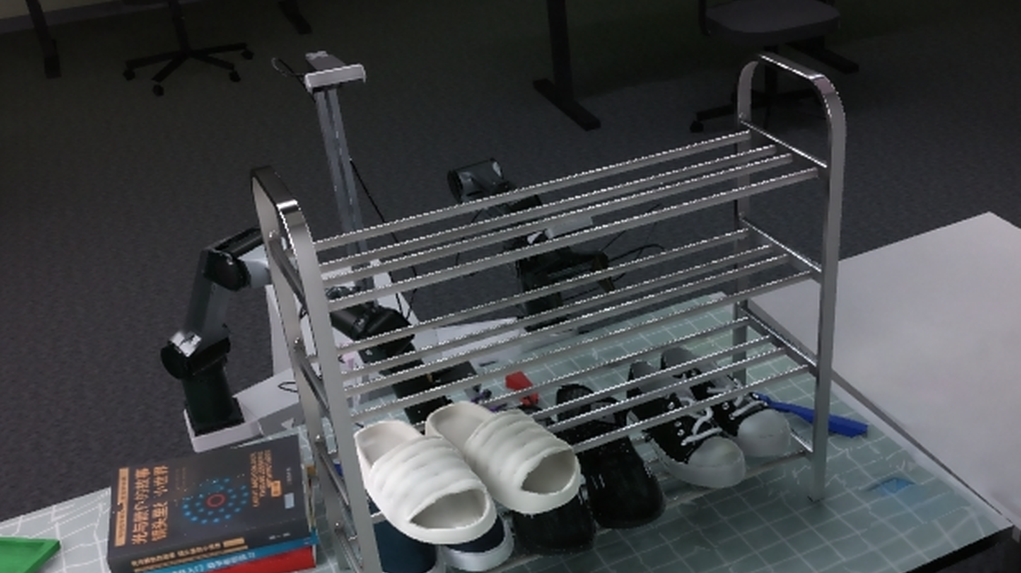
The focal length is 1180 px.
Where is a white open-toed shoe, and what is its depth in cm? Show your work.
Location: (419, 503)
Endpoints: (382, 512), (457, 453)
Apparent size = √((457 - 382)² + (512 - 453)²) = 95 px
Physical size ≈ 11.0 cm
Depth = focal length × physical size / apparent size = 1180 × 11.0 / 95 = 136.6 cm
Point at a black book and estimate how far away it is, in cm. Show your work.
Location: (151, 497)
Endpoints: (109, 523), (307, 487)
Apparent size = √((307 - 109)² + (523 - 487)²) = 201 px
Physical size ≈ 26.3 cm
Depth = focal length × physical size / apparent size = 1180 × 26.3 / 201 = 154.4 cm
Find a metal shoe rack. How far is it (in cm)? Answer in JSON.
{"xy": [306, 294], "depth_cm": 118.6}
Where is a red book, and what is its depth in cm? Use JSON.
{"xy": [263, 570], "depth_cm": 162.7}
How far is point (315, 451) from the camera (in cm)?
152.7
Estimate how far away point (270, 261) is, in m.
1.380
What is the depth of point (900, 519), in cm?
166.7
